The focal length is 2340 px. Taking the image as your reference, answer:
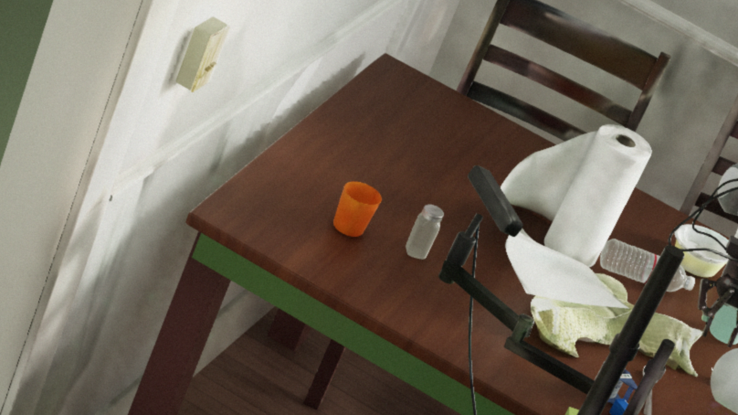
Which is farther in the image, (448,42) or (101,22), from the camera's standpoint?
(448,42)

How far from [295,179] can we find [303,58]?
300 millimetres

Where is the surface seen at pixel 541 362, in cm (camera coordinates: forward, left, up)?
(389.2, -28.6, -25.7)

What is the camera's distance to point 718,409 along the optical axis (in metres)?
4.480

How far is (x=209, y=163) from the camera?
4596mm

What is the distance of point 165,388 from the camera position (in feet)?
15.128

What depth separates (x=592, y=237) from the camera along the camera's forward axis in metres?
4.693

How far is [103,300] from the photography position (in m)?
4.440

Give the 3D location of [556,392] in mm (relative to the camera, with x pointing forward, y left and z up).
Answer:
(4332, -347, -342)

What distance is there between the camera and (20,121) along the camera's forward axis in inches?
157.75

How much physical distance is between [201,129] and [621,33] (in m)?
1.549

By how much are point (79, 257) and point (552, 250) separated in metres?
1.006

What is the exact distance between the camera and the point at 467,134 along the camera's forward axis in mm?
5035

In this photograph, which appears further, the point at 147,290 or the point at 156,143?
the point at 147,290

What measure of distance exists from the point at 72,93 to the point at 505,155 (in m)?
1.338

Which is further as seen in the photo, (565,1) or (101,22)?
(565,1)

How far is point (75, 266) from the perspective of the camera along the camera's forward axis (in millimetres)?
4155
